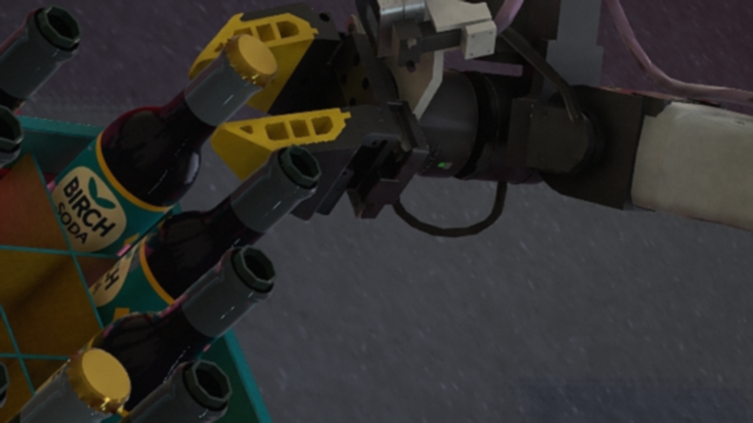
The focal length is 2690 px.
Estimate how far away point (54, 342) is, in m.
1.346
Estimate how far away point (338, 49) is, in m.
1.398
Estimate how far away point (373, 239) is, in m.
3.241
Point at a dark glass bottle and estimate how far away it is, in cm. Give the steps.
Position in the image: (161, 166)
Edge pixels: (132, 109), (196, 176)
Size in the image = √((196 − 132)² + (176 − 109)²) = 93 px
Physical size ≈ 4.7 cm
Depth = focal length × physical size / size in the image = 2690 × 4.7 / 93 = 135.9 cm
